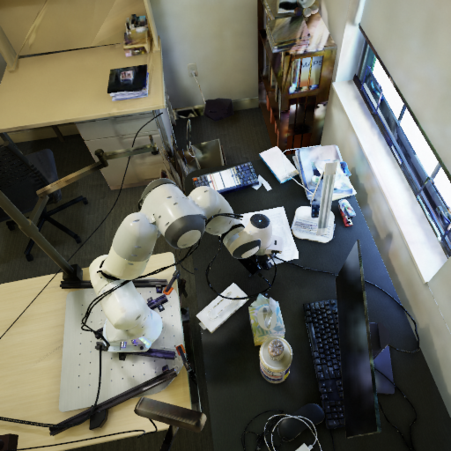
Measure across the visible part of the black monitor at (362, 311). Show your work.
Physical size ≈ 53.4 cm
Edge pixels: (358, 239), (371, 434)
Size in the image = √((371 − 358)² + (434 − 239)²) = 195 px
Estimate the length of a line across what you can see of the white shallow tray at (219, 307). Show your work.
Physical size ≈ 9.3 cm
Edge pixels: (213, 300), (228, 316)
Size in the image = √((228 − 213)² + (316 − 300)²) = 22 px
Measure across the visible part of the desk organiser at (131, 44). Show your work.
Physical size ≈ 18.7 cm
Edge pixels: (123, 39), (150, 35)
Size in the image = √((150 − 123)² + (39 − 35)²) = 27 px
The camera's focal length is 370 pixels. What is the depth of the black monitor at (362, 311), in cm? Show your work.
Depth = focal length × physical size ÷ size in the image = 370 × 53.4 ÷ 195 = 101.3 cm
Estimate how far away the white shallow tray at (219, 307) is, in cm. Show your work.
Depth = focal length × physical size ÷ size in the image = 370 × 9.3 ÷ 22 = 156.4 cm
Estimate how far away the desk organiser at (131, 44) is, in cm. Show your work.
Depth = focal length × physical size ÷ size in the image = 370 × 18.7 ÷ 27 = 256.3 cm
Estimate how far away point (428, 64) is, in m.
1.35
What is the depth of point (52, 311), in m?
1.54
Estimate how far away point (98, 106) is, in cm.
227.4
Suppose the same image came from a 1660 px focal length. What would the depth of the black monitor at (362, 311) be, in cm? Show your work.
Depth = focal length × physical size ÷ size in the image = 1660 × 53.4 ÷ 195 = 454.6 cm
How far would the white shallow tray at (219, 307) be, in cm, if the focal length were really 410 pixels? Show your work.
Depth = focal length × physical size ÷ size in the image = 410 × 9.3 ÷ 22 = 173.3 cm
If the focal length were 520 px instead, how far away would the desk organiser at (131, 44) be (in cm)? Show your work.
Depth = focal length × physical size ÷ size in the image = 520 × 18.7 ÷ 27 = 360.1 cm
